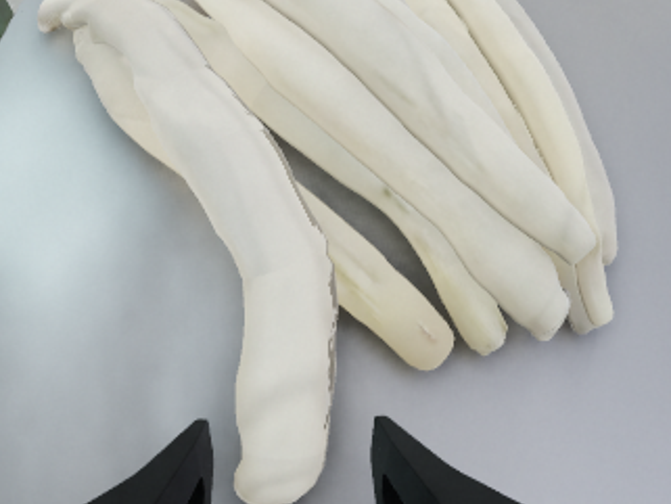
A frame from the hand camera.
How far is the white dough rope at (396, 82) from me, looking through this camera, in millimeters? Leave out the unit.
185
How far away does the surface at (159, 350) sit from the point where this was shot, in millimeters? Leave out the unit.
189
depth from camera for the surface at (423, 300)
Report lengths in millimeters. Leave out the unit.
194
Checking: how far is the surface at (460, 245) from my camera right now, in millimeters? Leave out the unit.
190
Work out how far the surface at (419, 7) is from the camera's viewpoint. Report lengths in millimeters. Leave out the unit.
252
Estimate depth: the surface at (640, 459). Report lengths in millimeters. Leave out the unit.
197
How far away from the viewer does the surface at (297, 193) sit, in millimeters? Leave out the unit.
177
